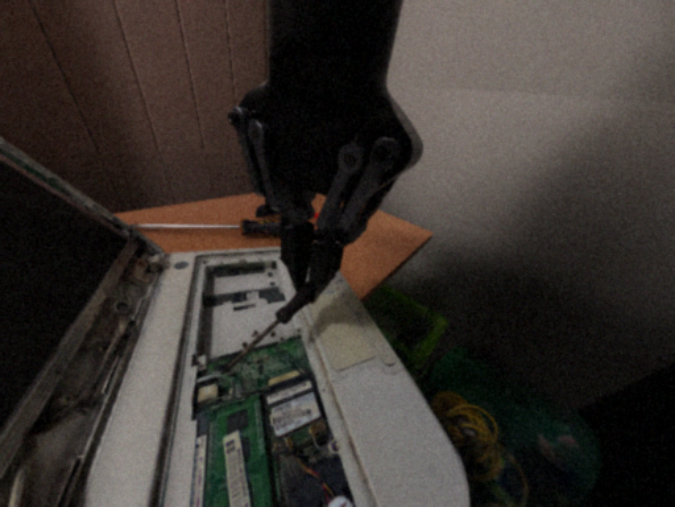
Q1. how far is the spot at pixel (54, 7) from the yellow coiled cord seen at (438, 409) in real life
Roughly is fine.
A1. around 126 cm

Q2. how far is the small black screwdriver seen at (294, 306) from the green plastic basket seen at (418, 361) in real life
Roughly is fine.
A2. around 66 cm

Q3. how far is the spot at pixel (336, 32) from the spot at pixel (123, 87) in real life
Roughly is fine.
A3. around 54 cm

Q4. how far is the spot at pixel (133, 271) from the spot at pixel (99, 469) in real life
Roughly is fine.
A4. around 13 cm

